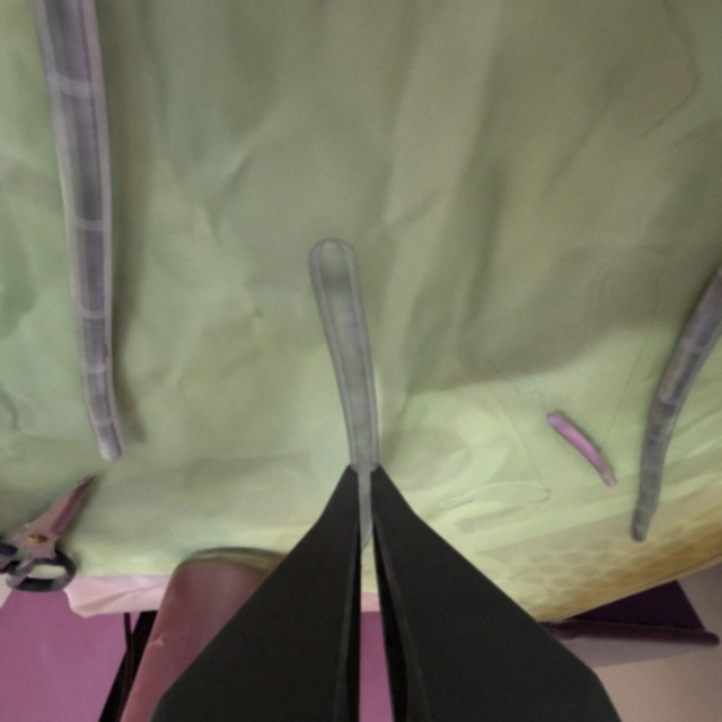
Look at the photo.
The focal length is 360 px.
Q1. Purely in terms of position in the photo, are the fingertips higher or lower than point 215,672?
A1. higher

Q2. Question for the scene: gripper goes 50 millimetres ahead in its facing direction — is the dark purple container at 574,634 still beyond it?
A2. yep

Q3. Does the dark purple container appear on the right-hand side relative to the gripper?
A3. yep

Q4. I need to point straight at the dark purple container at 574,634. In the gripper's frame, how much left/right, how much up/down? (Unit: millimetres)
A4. right: 220 millimetres, then down: 325 millimetres

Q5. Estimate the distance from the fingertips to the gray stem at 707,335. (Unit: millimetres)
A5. 113 millimetres

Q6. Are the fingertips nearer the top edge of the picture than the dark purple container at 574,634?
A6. yep

